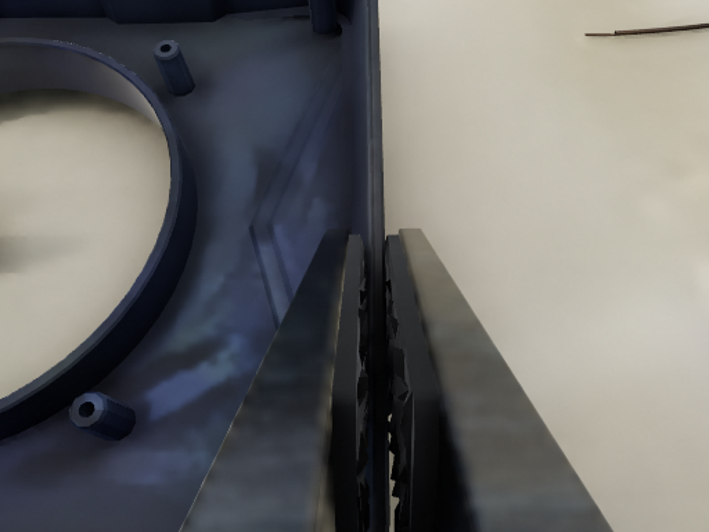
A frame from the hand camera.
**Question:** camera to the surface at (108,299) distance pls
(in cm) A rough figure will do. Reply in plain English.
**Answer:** Its depth is about 13 centimetres.

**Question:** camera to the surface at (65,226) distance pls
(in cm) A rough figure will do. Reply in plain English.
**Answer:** Its depth is about 14 centimetres.

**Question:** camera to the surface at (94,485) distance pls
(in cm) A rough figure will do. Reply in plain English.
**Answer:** Its depth is about 10 centimetres.

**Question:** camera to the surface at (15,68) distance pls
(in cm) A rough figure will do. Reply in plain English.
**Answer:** Its depth is about 14 centimetres.

